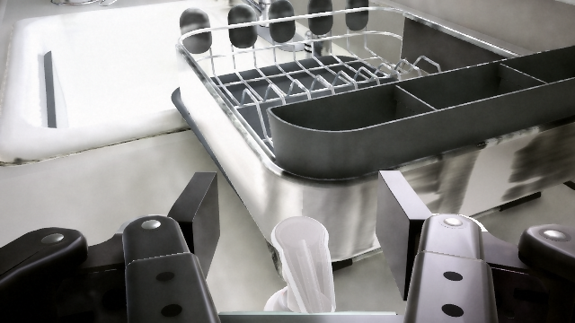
What's the depth of point 230,190 in this frame? (Unit: inches)

18.6 in

Is the dish rack near 283,115 less than 20 in away from where the picture was taken? (yes/no)

Yes

From the camera, how far is point 4,216? (Unit: inches)

17.3 in

Estimate how far from the lens point 386,274 is. (Unit: inches)

14.7 in

Pick the farther one: point 243,208 or point 287,144.

Point 243,208

More than 32 in between the camera and point 488,89? (yes/no)

No

depth from camera for point 18,18
(Unit: inches)

40.7 in

Checking: how far is the dish rack near 283,115 from point 18,18? (Unit: inches)

39.5 in

